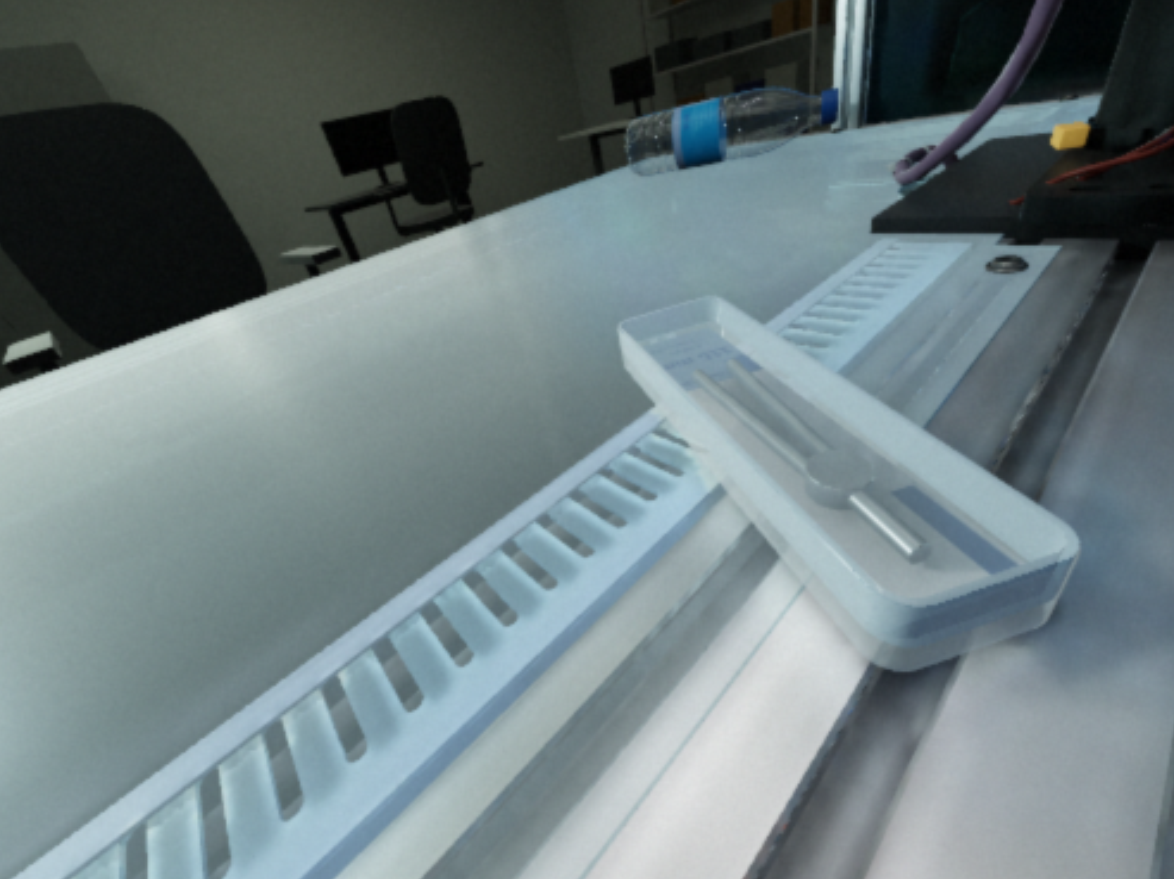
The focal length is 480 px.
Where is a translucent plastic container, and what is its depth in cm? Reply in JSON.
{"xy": [856, 546], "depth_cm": 7.2}
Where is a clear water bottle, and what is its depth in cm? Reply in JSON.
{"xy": [708, 122], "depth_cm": 49.5}
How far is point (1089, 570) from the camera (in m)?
0.080
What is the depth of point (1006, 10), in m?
0.432
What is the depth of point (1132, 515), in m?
0.087
